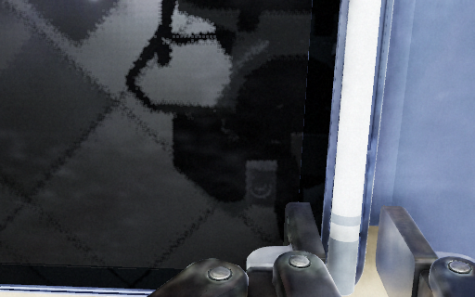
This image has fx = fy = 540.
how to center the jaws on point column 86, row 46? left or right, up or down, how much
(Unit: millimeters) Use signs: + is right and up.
-79, 57

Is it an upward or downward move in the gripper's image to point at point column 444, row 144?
up

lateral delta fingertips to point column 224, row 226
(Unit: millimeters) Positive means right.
-38

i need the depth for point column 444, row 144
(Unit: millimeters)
175

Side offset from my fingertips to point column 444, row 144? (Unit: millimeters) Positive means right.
34

